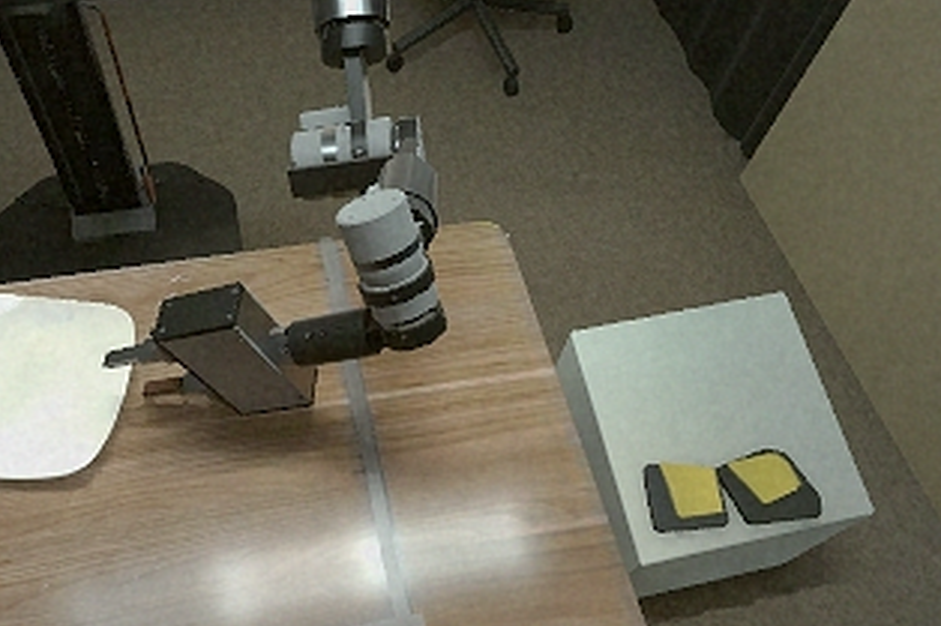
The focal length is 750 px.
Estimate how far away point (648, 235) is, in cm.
205.7
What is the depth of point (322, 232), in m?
2.032
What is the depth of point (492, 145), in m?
2.202
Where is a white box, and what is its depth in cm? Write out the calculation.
Pixel: (753, 402)
Endpoints: (669, 314), (760, 568)
Apparent size = sqrt((760 - 669)**2 + (568 - 314)**2) = 270 px
Physical size ~ 54.6 cm
Distance from the camera = focal length * physical size / apparent size = 750 * 54.6 / 270 = 151.7 cm
